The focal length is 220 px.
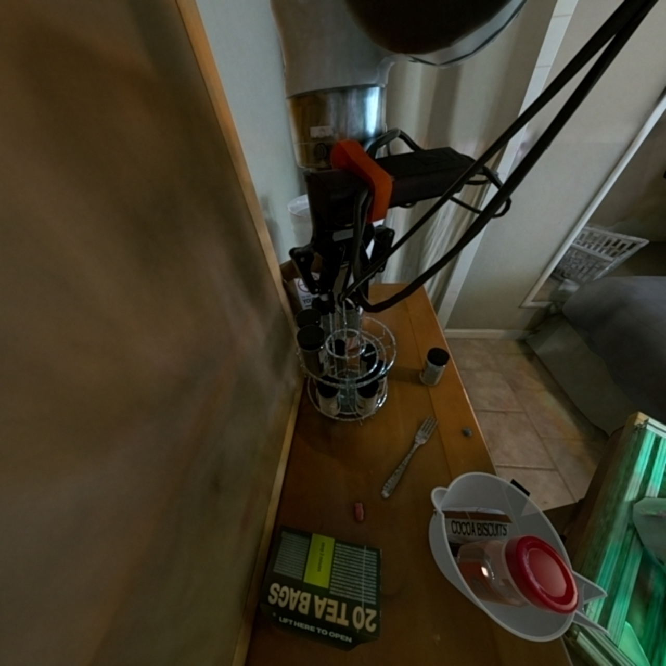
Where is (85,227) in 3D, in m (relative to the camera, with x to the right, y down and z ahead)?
(-0.143, -0.061, 0.128)

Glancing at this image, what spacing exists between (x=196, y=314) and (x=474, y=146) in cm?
124.8

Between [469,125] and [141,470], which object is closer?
[141,470]

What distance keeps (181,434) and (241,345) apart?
119 mm

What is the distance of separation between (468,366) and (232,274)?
5.867 ft

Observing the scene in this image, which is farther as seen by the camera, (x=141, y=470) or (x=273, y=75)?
(x=273, y=75)

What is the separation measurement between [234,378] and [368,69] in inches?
11.94

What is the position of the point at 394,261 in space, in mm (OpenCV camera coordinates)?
(344, -400, 1251)

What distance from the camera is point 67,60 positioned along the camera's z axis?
123mm

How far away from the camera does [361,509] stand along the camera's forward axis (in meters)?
0.368

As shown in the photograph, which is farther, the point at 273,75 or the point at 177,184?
the point at 273,75

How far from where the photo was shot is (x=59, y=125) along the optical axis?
0.118m

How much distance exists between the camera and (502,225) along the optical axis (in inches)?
48.93

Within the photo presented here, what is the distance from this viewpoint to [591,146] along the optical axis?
0.993 meters

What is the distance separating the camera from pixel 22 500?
0.102 metres

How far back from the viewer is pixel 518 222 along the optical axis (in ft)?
4.021

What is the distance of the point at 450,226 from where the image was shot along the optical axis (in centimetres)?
113.1

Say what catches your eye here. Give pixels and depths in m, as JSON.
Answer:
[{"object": "red lidded jar", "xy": [477, 560], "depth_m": 0.269}, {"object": "spice jar", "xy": [309, 349], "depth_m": 0.338}, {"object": "wire spice rack", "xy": [348, 406], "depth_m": 0.498}, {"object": "green box", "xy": [338, 581], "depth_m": 0.259}, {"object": "silver fork", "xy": [420, 436], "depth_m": 0.450}]
